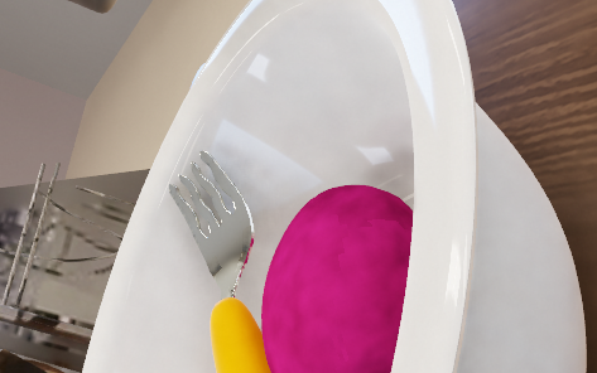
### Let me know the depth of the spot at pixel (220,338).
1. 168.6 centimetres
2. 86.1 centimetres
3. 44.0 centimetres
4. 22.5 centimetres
4.

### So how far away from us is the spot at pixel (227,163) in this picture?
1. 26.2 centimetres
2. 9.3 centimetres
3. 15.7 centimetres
1.

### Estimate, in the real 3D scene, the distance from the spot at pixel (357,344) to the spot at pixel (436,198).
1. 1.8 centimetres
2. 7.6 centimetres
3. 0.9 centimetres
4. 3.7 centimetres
2.

